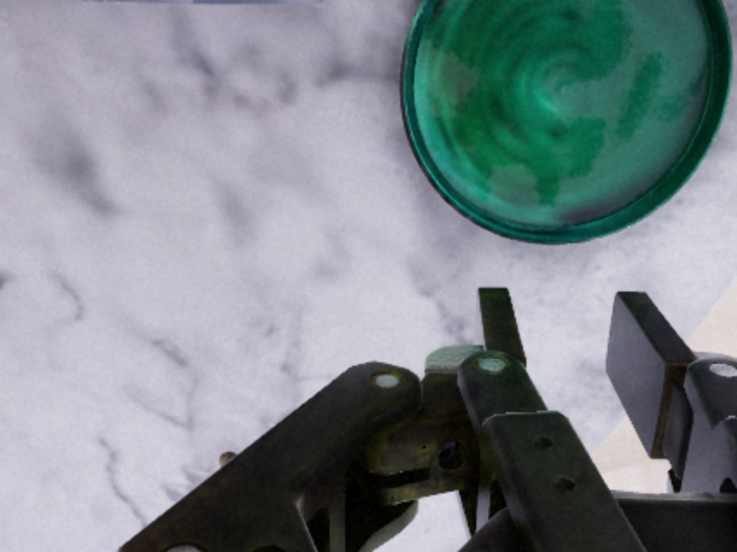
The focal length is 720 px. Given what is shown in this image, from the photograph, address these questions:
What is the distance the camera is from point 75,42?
0.209 metres

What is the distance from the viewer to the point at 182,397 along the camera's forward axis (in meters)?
0.248

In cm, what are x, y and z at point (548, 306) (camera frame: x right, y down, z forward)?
(5.8, 1.0, 22.7)

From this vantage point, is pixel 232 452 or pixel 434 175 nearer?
pixel 434 175

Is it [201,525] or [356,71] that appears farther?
[356,71]

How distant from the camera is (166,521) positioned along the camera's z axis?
8.7 cm

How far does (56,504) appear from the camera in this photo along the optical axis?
10.54 inches

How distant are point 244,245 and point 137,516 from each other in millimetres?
115

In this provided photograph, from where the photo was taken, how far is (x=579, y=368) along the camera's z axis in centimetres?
23.4

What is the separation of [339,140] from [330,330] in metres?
0.062

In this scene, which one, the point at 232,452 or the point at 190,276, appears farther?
the point at 232,452

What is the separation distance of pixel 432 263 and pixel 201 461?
0.110 meters

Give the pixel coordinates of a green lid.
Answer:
[551,76]

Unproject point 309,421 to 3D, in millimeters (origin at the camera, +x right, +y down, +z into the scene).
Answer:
(-8, 22, 107)

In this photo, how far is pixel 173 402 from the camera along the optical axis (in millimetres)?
249

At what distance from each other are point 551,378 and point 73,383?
16.1cm

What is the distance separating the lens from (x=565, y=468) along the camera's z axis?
88 mm

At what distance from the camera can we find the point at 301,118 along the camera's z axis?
0.212 meters
